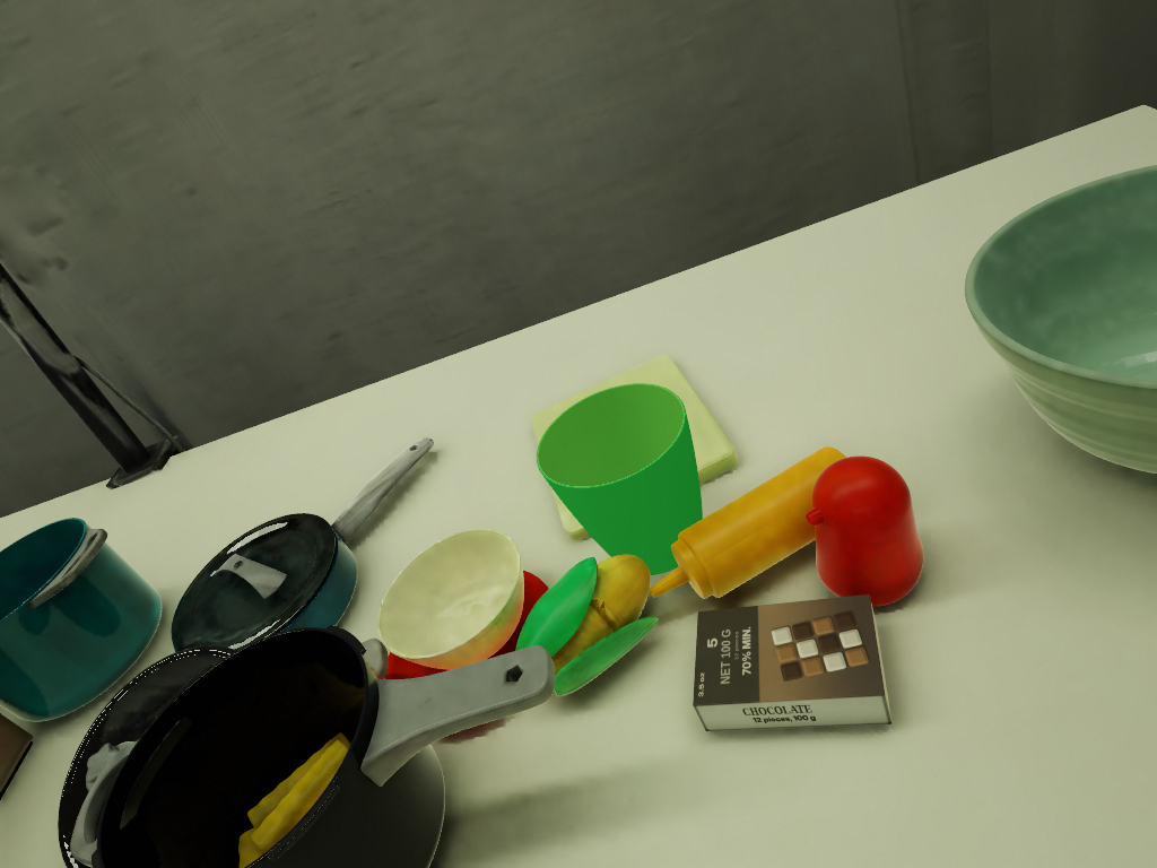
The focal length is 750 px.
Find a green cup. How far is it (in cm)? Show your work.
Pixel: (645, 492)
Endpoints: (579, 522), (691, 432)
Apparent size = √((691 − 579)² + (522 − 432)²) = 144 px
Actual size ≈ 6.9 cm
Distance = focal length × actual size / apparent size = 750 × 6.9 / 144 = 35.9 cm
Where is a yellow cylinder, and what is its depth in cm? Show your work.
Pixel: (738, 537)
Endpoints: (733, 500), (772, 566)
Apparent size = √((772 − 733)² + (566 − 500)²) = 77 px
Actual size ≈ 3.5 cm
Distance = focal length × actual size / apparent size = 750 × 3.5 / 77 = 34.1 cm
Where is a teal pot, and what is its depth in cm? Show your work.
Pixel: (59, 654)
Endpoints: (80, 519), (80, 707)
Apparent size = 707 − 519 = 188 px
Actual size ≈ 12.5 cm
Distance = focal length × actual size / apparent size = 750 × 12.5 / 188 = 49.9 cm
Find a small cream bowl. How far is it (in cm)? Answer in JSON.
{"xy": [454, 607], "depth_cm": 41.9}
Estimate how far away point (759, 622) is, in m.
0.324
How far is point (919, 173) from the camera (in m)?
0.848
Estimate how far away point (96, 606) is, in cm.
48.1
